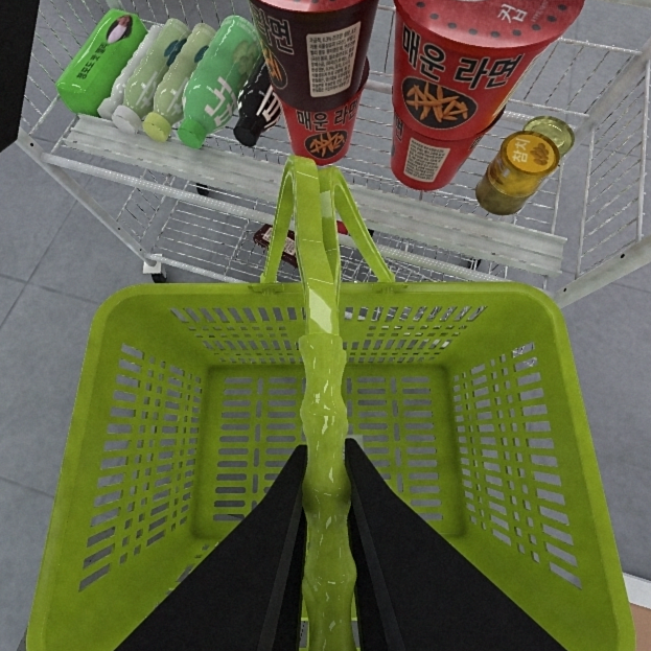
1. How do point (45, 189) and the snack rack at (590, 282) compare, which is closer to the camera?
snack rack at (590, 282)
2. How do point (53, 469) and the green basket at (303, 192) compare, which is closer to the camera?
green basket at (303, 192)
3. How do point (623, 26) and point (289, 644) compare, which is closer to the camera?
point (289, 644)
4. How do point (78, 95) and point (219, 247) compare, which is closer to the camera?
point (78, 95)
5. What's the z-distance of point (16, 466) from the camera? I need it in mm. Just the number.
674
